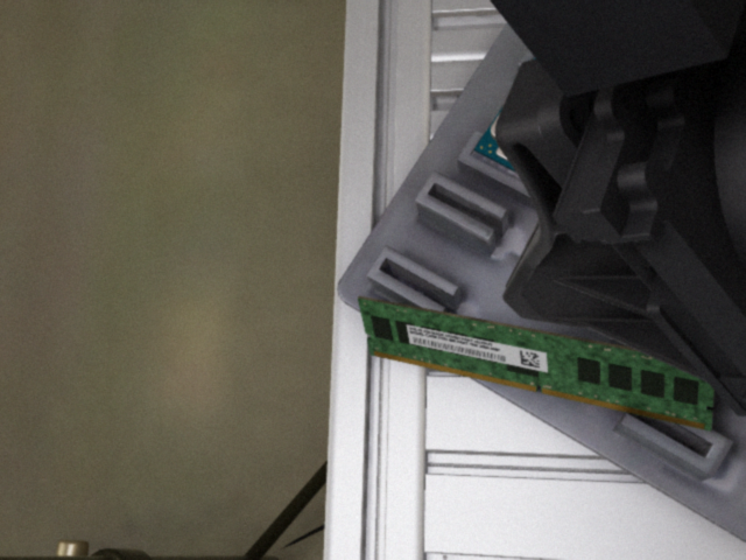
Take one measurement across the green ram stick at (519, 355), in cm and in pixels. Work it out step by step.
True span ≈ 13.2 cm
Edges: (362, 320), (714, 399)
Span in the image = √((714 - 362)² + (399 - 320)²) = 361 px
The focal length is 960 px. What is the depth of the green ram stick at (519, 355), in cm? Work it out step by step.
Depth = focal length · true span / span in the image = 960 · 13.2 / 361 = 35.1 cm
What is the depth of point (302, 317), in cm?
119.6
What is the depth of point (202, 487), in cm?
116.4
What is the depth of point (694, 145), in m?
0.18
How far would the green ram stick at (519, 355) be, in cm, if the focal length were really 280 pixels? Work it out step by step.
Depth = focal length · true span / span in the image = 280 · 13.2 / 361 = 10.2 cm
